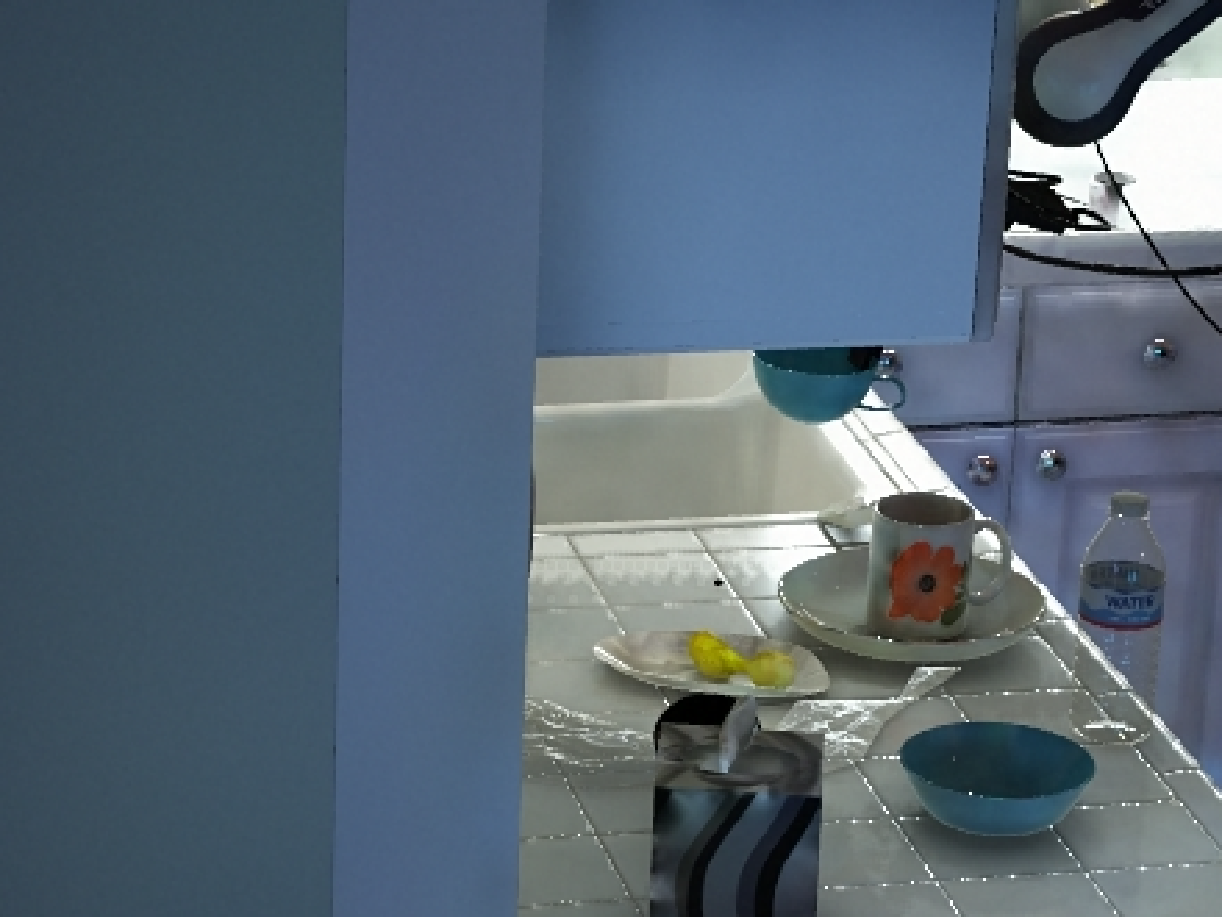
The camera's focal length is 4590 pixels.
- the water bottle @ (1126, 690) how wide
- 0.06 metres.
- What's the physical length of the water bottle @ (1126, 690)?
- 0.18 metres.
